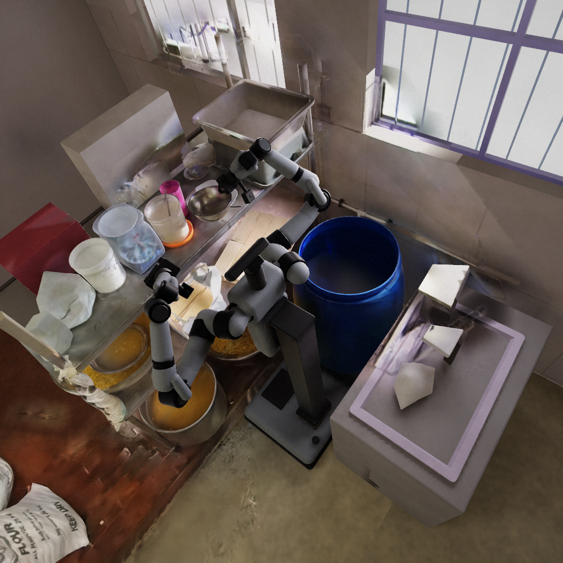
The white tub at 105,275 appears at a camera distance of 4.8 feet.
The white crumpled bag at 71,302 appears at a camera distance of 4.8 feet.
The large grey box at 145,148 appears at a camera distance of 5.6 feet.
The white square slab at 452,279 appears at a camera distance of 5.3 feet.
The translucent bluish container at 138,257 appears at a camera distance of 5.0 feet.
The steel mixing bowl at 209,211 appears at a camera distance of 5.3 feet.
